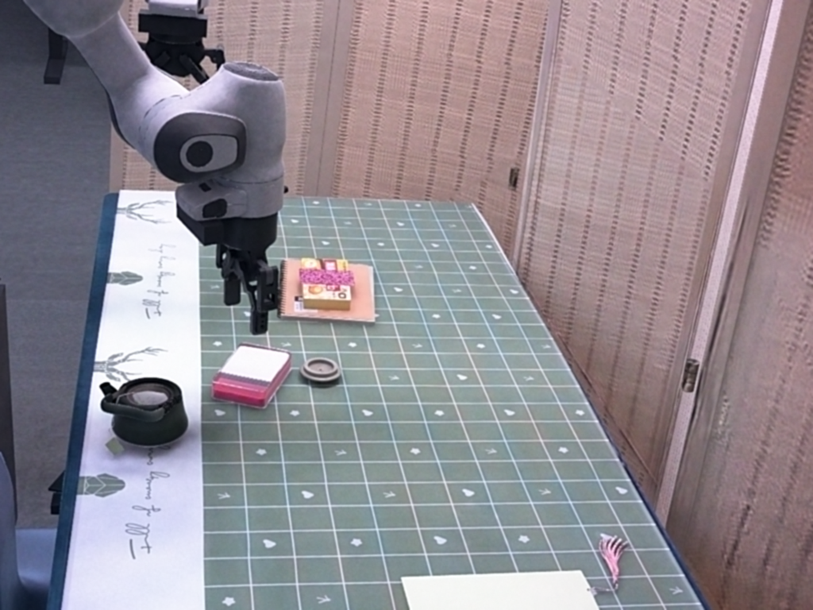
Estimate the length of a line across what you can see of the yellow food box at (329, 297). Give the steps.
True size ≈ 7.6 cm
Opposite edges: (302, 296), (350, 298)
Size in the image = √((350 − 302)² + (298 − 296)²) = 48 px
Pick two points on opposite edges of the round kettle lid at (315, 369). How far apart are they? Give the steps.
True size ≈ 6.0 cm
Opposite edges: (299, 369), (341, 369)
Size in the image = 341 − 299 = 42 px
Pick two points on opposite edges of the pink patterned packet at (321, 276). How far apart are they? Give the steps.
True size ≈ 8.8 cm
Opposite edges: (299, 276), (353, 278)
Size in the image = √((353 − 299)² + (278 − 276)²) = 54 px
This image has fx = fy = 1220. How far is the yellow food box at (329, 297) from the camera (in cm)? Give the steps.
Distance = focal length × true size / size in the image = 1220 × 7.6 / 48 = 193.2 cm
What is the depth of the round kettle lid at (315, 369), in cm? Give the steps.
Distance = focal length × true size / size in the image = 1220 × 6.0 / 42 = 174.3 cm
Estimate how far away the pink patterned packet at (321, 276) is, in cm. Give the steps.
Distance = focal length × true size / size in the image = 1220 × 8.8 / 54 = 198.8 cm
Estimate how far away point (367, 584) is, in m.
1.343
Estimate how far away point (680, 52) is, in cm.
179.3
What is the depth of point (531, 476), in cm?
156.5
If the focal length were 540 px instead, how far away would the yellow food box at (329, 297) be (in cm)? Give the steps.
Distance = focal length × true size / size in the image = 540 × 7.6 / 48 = 85.5 cm
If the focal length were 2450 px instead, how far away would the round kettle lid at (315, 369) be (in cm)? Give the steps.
Distance = focal length × true size / size in the image = 2450 × 6.0 / 42 = 350.0 cm
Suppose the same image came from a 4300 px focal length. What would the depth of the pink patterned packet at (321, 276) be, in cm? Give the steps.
Distance = focal length × true size / size in the image = 4300 × 8.8 / 54 = 700.7 cm
